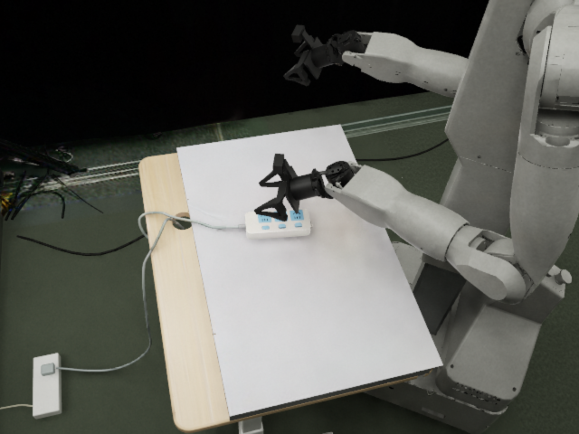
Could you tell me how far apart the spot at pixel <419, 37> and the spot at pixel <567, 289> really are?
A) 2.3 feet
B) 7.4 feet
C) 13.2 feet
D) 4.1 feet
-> D)
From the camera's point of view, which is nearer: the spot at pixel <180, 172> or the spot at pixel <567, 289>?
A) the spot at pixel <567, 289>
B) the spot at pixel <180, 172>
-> B)
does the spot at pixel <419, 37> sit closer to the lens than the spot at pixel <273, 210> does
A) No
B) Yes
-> A)
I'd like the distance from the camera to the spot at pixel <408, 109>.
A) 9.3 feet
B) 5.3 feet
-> A)
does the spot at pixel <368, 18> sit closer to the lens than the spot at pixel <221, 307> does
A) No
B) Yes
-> A)
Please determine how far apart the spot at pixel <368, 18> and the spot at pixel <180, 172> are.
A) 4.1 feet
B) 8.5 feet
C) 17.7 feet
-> A)
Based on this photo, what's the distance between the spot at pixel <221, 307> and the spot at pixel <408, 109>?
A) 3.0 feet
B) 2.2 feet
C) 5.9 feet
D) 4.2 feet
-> C)
